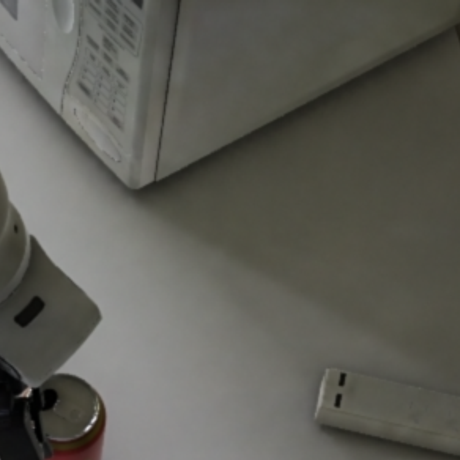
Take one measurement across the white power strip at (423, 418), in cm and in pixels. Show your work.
Physical span ≈ 4.5 cm
Opposite edges: (418, 445), (430, 390)
Span in pixels = √((430 − 418)² + (445 − 390)²) = 56 px
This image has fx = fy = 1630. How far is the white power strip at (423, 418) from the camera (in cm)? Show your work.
Distance from the camera = focal length × physical span ÷ span in pixels = 1630 × 4.5 ÷ 56 = 131.0 cm
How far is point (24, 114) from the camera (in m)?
1.461
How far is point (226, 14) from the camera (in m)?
1.262
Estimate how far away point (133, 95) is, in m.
1.304
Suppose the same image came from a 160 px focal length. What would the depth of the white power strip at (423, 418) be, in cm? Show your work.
Distance from the camera = focal length × physical span ÷ span in pixels = 160 × 4.5 ÷ 56 = 12.9 cm
